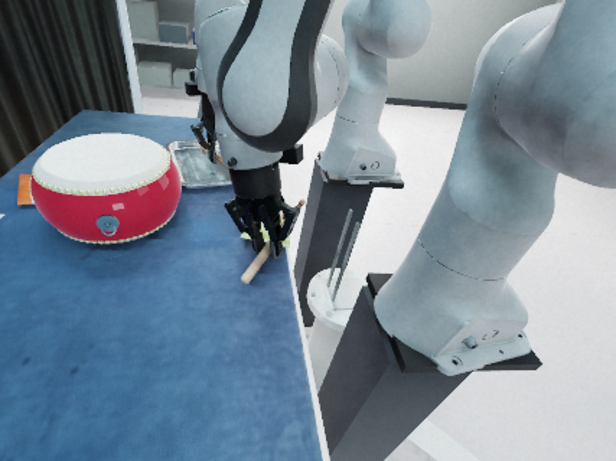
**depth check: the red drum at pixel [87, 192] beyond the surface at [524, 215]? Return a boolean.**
true

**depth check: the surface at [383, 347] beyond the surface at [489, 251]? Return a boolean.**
true

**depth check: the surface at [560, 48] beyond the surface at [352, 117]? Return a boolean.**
false

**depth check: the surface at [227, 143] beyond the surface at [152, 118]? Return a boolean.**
false

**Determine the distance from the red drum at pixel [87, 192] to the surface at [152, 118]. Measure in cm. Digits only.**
64.8

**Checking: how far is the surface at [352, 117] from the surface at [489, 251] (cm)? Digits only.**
50.7

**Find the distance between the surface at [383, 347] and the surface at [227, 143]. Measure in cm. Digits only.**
36.0

